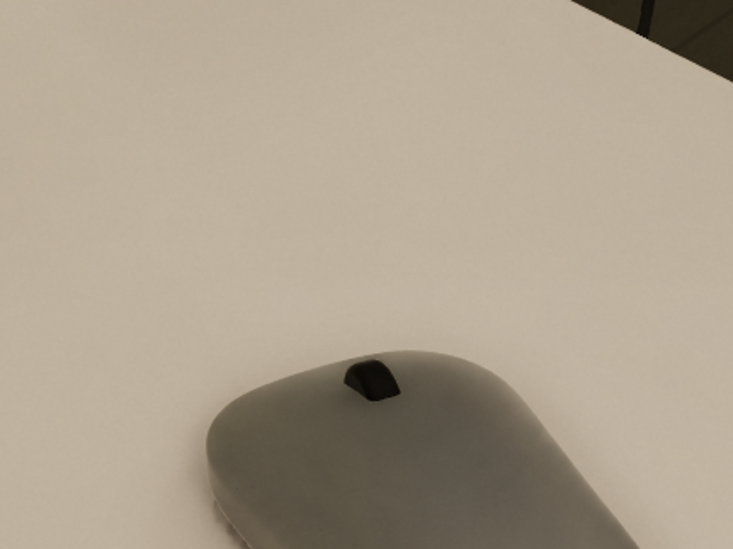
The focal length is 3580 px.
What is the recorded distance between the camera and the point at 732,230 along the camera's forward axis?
0.797 meters

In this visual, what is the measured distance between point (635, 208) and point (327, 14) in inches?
4.02

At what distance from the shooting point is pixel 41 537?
720 mm

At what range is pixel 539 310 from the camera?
2.544ft

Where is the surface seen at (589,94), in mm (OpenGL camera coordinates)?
(52, 42, -836)

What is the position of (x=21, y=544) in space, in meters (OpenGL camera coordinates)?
(-0.069, -0.054, -0.718)

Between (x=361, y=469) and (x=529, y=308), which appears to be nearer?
(x=361, y=469)

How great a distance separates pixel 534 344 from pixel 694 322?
0.036 m

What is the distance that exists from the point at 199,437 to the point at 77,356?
1.47 inches

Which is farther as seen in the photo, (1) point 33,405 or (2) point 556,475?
(1) point 33,405

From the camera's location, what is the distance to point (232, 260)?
0.788 meters

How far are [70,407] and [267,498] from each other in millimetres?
72

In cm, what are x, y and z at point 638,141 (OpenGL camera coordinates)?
(6.3, 3.0, -82.2)

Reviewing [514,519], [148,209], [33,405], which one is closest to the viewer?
[514,519]

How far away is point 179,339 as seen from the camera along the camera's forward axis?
76.7 cm

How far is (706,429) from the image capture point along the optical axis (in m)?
0.746

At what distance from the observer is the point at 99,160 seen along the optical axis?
2.676 ft

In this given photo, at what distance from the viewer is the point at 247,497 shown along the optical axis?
701mm

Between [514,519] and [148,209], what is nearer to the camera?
[514,519]

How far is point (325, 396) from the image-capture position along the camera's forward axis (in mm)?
712

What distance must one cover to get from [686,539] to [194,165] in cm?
16.0

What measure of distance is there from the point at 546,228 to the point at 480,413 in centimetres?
10.8

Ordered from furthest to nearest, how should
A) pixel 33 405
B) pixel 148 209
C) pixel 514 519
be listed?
1. pixel 148 209
2. pixel 33 405
3. pixel 514 519
